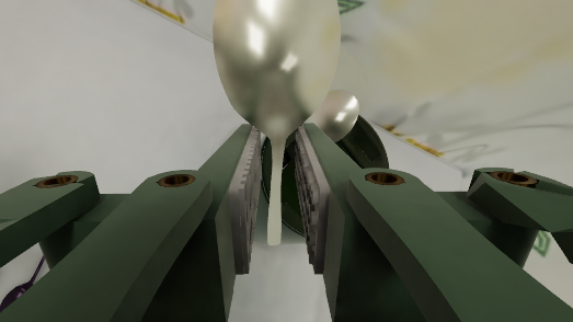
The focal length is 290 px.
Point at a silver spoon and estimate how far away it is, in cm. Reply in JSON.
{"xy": [287, 13], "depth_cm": 7.9}
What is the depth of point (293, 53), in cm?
8.3
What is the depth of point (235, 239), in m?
0.064
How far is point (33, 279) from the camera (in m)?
0.396
